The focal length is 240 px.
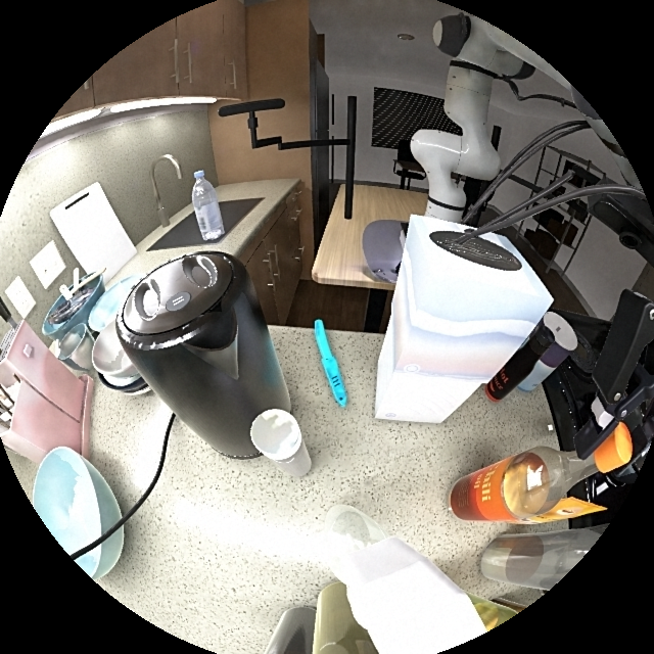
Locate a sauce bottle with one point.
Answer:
(533, 478)

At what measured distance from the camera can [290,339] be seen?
0.438 meters

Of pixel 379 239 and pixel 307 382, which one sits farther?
pixel 379 239

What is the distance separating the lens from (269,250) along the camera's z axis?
1.050 meters

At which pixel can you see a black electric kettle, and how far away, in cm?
[214,355], 13.0 cm

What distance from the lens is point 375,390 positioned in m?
0.366

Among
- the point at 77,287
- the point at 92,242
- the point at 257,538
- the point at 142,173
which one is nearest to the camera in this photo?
the point at 257,538

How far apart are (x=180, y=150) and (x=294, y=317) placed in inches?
53.19

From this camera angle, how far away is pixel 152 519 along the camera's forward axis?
0.200 meters

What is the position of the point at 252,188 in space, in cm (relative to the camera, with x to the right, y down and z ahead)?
(-44.6, -83.4, 121.6)

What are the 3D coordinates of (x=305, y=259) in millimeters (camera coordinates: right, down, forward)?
(-175, -540, 1832)

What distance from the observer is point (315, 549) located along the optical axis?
0.206m

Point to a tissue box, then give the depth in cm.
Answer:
(477, 307), 15.4 cm

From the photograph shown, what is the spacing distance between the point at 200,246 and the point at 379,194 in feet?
3.614

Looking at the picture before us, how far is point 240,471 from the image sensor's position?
0.275 m

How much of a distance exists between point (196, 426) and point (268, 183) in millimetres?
1500

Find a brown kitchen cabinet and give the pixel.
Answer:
(281,233)

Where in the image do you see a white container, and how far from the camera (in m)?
(289, 450), 0.161 m

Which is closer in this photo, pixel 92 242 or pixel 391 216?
pixel 92 242

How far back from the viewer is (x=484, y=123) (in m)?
0.322

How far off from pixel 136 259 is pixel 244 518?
0.963 m

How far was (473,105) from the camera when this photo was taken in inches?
11.34
